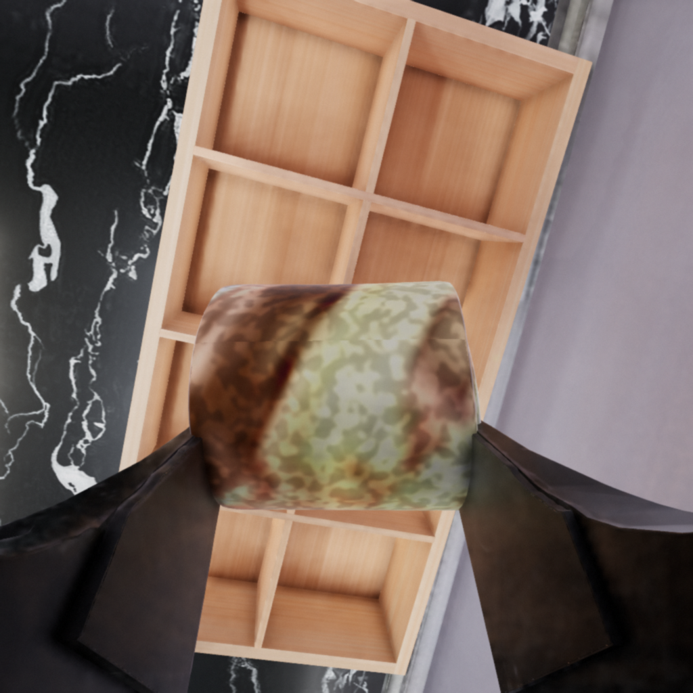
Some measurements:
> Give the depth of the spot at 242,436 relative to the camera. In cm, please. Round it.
Depth: 12 centimetres.
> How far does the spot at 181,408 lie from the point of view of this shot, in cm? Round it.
The spot at 181,408 sits about 29 centimetres away.
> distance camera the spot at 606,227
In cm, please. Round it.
Its depth is about 31 centimetres.
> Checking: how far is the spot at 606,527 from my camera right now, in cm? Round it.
Around 7 centimetres.
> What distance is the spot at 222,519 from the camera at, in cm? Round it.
The spot at 222,519 sits about 30 centimetres away.
